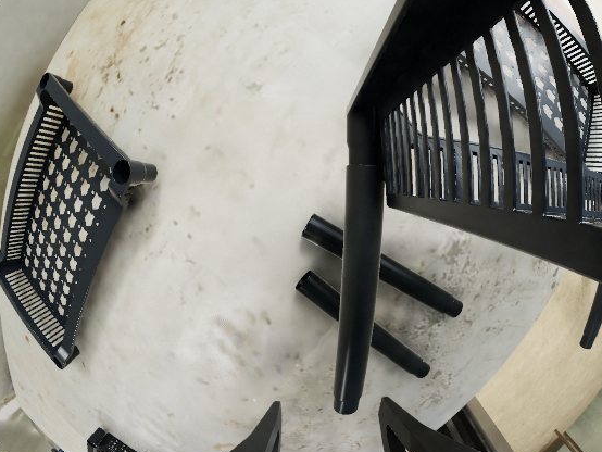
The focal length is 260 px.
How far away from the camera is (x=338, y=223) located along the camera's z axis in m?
0.182

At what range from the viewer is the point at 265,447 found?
67 millimetres

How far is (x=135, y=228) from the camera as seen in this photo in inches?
7.45

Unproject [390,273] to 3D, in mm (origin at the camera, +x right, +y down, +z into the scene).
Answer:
(59, 31, 167)

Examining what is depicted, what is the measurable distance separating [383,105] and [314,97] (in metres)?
0.094

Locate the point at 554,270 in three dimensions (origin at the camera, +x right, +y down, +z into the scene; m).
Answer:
(0.259, 0.046, 0.179)

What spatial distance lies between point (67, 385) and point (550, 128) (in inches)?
25.12

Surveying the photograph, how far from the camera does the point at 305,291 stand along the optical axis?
0.171 m

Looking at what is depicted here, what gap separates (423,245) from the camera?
0.595 feet

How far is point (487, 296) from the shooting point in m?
0.186

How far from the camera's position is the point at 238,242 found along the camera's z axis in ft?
0.613

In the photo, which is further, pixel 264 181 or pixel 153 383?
pixel 153 383

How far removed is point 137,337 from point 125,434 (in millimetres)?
223

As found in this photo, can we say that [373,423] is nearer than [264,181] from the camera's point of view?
No

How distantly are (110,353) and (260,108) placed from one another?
28.9 centimetres

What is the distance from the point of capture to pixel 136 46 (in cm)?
16.5

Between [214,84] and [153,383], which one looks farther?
[153,383]
